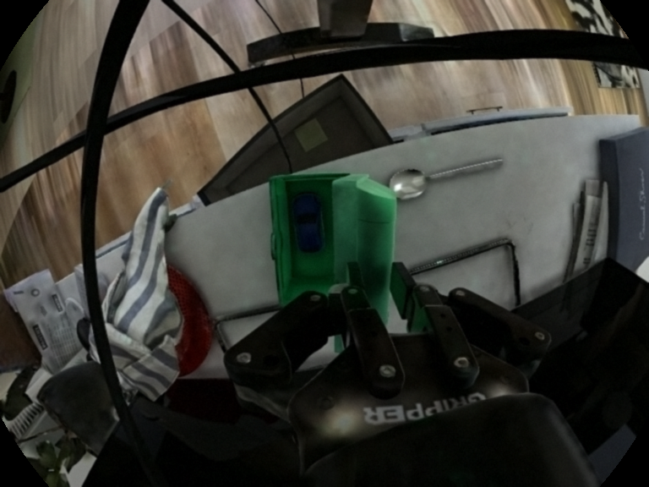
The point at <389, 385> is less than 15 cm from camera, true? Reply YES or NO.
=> YES
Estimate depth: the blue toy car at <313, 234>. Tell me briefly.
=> 27.8 cm.
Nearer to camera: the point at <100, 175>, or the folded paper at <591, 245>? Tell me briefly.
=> The folded paper at <591, 245> is closer to the camera.
